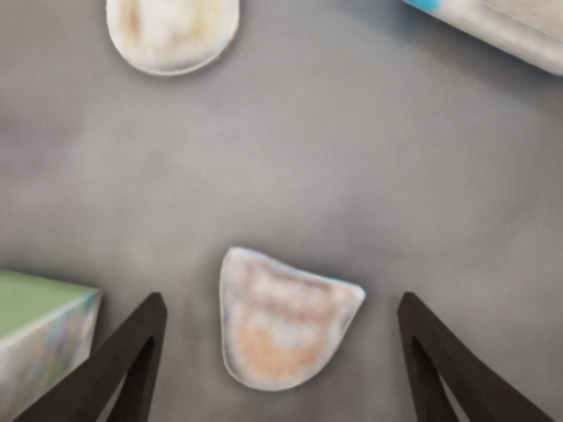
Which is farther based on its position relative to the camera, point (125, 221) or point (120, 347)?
point (125, 221)

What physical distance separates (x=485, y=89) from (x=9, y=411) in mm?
216

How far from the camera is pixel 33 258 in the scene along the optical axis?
0.503 feet

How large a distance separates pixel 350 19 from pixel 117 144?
0.116 metres

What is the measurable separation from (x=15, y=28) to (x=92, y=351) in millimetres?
149

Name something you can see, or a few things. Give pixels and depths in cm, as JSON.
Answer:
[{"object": "flat fan-shaped trinket", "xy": [300, 315], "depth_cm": 14.9}]

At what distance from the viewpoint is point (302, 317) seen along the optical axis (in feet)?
0.490

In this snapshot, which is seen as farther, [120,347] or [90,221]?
[90,221]

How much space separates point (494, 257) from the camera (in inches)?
5.90

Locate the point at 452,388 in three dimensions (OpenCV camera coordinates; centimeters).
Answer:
(4.7, 4.9, 9.2)

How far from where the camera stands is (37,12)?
0.473 ft

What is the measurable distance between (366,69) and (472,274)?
10.3cm

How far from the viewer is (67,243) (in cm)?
15.2

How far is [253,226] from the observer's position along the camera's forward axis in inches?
5.92

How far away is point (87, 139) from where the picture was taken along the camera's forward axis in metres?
0.148

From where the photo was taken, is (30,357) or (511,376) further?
(511,376)

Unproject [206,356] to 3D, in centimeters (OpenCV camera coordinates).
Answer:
(-3.6, 6.9, 15.6)

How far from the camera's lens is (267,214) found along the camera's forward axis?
0.150 metres
